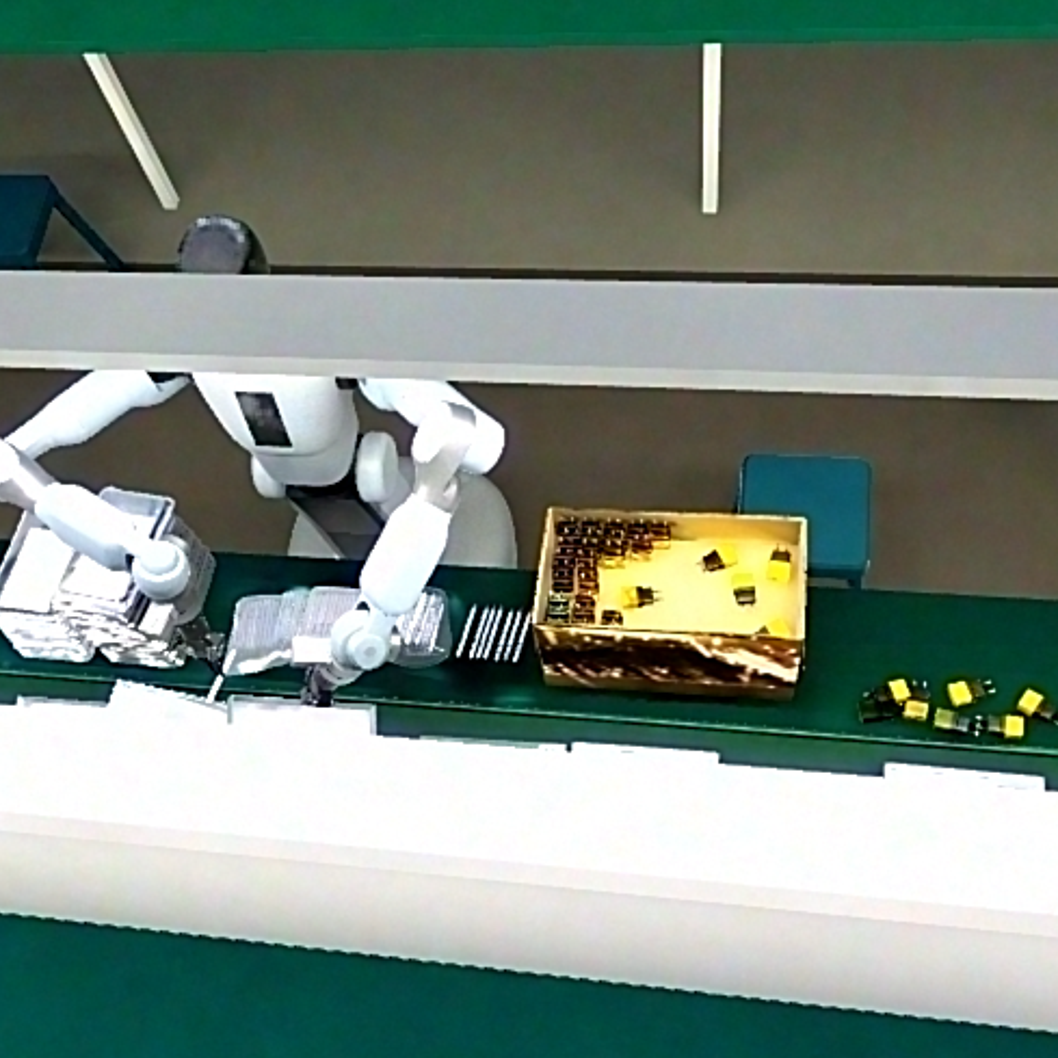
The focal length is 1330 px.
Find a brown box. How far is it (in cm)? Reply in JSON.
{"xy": [710, 654], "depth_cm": 230.3}
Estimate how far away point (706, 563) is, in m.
2.405
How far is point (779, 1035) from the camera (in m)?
2.195
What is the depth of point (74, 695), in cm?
264.1
